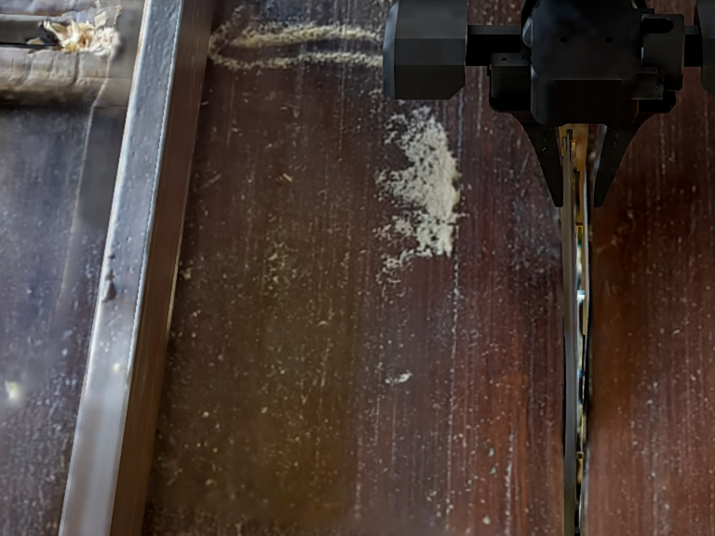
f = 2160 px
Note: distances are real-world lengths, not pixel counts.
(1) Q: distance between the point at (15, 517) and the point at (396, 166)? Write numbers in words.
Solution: two hundred sixty-three millimetres
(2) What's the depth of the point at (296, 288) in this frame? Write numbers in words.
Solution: one thousand seventy-three millimetres
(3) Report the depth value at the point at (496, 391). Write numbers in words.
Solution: one thousand forty-two millimetres
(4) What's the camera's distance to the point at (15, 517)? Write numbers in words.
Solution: one thousand eighteen millimetres
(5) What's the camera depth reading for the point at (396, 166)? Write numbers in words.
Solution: one thousand one hundred five millimetres
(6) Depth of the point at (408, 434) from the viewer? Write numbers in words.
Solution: one thousand thirty-three millimetres
